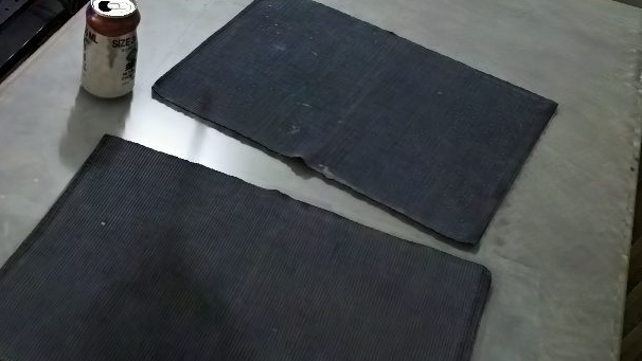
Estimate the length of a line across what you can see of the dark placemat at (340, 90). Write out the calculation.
Actual span ≈ 43.4 cm
Edge pixels: (217, 30), (516, 177)
Apparent span = √((516 − 217)² + (177 − 30)²) = 333 px
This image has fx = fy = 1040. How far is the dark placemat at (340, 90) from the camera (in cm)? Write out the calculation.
Depth = focal length × actual span ÷ apparent span = 1040 × 43.4 ÷ 333 = 135.5 cm
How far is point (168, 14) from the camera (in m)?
1.440
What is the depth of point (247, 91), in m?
1.310
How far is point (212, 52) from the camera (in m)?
1.372
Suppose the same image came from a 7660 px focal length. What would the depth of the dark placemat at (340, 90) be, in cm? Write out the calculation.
Depth = focal length × actual span ÷ apparent span = 7660 × 43.4 ÷ 333 = 998.3 cm
